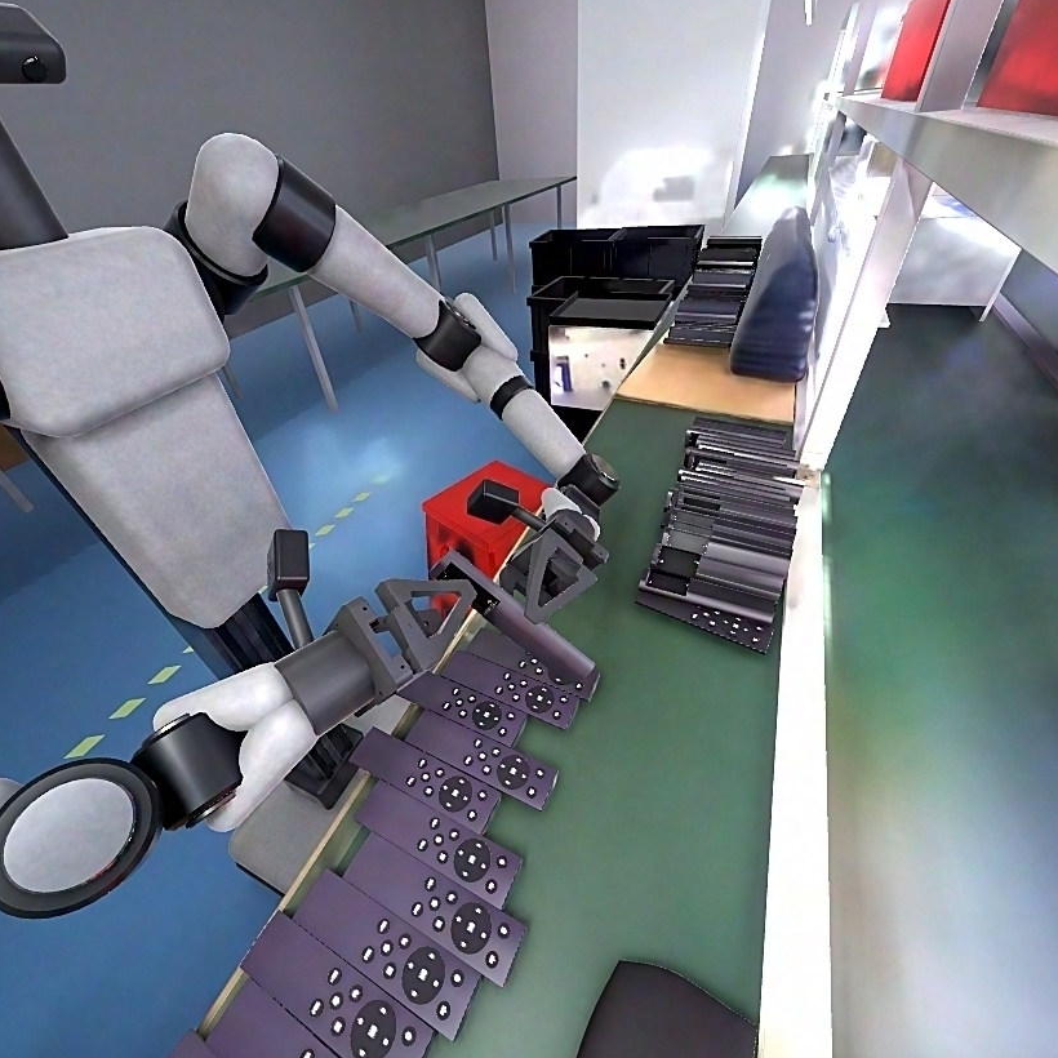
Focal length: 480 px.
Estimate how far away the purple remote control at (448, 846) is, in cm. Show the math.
Actual size ~ 16.8 cm
Edges: (366, 797), (514, 886)
Size in pixels = sqrt((514 - 366)**2 + (886 - 797)**2) = 173 px
Depth = focal length * actual size / size in pixels = 480 * 16.8 / 173 = 46.6 cm
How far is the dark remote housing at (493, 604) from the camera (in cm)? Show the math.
Actual size ~ 16.9 cm
Edges: (438, 560), (586, 677)
Size in pixels = sqrt((586 - 438)**2 + (677 - 560)**2) = 189 px
Depth = focal length * actual size / size in pixels = 480 * 16.9 / 189 = 42.9 cm
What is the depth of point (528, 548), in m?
0.478
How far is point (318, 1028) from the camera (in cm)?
36.8
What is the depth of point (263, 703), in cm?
29.1
